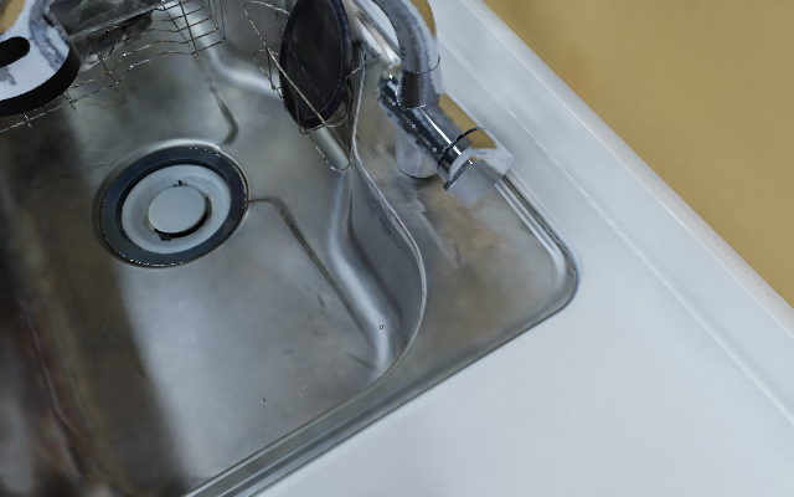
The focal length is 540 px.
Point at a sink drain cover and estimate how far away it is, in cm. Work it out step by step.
Position in the image: (173, 198)
Edges: (121, 222), (230, 195)
Size in pixels = sqrt((230 - 121)^2 + (222 - 195)^2) = 112 px
Actual size ≈ 14.3 cm
Distance from the camera = focal length * actual size / size in pixels = 540 * 14.3 / 112 = 68.9 cm
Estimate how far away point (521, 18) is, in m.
0.47
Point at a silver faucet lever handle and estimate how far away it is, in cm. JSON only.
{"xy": [470, 173], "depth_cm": 35.7}
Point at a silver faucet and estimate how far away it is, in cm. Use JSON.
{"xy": [431, 107], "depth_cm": 41.5}
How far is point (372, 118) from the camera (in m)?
0.54
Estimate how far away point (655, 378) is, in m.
0.40
